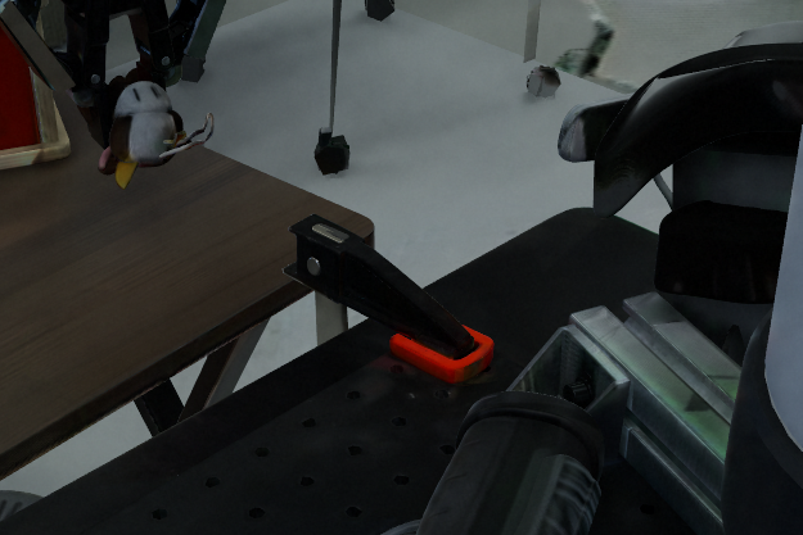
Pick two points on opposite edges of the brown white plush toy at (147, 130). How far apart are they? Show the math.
Real size ≈ 5.4 cm
Opposite edges: (116, 182), (168, 96)
Size in pixels = √((168 − 116)² + (182 − 96)²) = 100 px
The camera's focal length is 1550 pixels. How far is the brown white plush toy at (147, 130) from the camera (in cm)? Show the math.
Depth = focal length × real size / size in pixels = 1550 × 5.4 / 100 = 83.7 cm
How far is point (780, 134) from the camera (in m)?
0.536
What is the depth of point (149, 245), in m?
0.879
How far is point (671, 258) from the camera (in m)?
0.574
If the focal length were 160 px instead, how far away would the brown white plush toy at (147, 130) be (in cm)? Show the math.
Depth = focal length × real size / size in pixels = 160 × 5.4 / 100 = 8.6 cm
